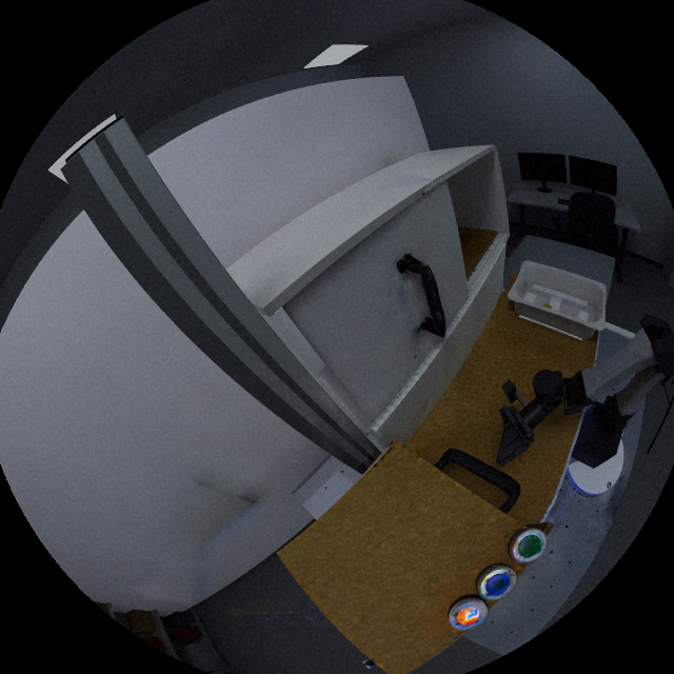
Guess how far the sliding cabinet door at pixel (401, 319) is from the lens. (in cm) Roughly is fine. around 50 centimeters
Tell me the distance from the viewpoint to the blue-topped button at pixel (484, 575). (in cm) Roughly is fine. around 22 centimeters
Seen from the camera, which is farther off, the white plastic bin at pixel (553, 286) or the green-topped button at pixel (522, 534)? the white plastic bin
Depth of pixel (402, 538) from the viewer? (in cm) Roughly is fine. around 36 centimeters
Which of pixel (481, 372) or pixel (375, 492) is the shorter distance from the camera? pixel (375, 492)
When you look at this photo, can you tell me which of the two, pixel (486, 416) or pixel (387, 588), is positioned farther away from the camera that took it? pixel (486, 416)
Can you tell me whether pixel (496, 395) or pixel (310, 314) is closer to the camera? pixel (310, 314)
